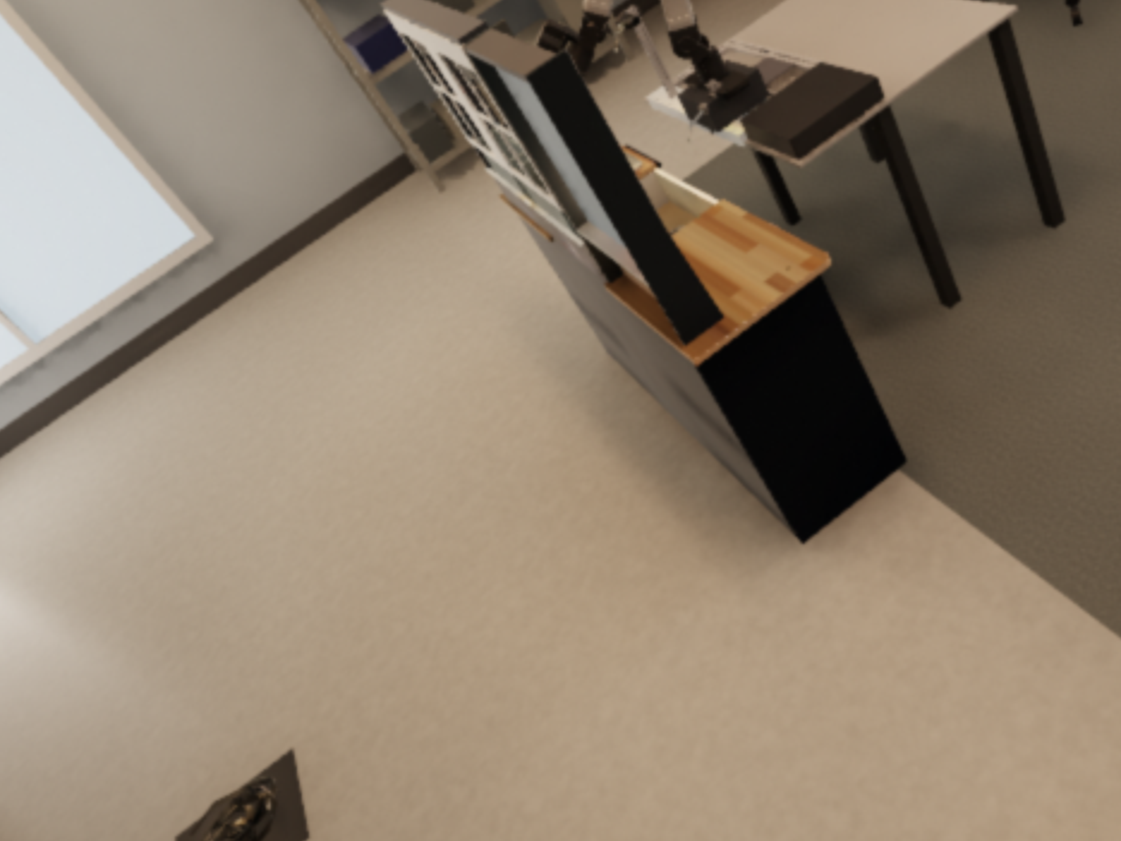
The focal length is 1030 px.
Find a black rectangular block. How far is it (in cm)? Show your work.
Location: (820, 118)
Endpoints: (761, 145), (864, 72)
Size in pixels = √((864 - 761)² + (145 - 72)²) = 126 px
Real size ≈ 24.1 cm
Distance from the camera = focal length × real size / size in pixels = 1030 × 24.1 / 126 = 197.0 cm
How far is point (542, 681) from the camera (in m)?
2.053
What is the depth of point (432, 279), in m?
3.745
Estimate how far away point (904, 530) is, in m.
1.915
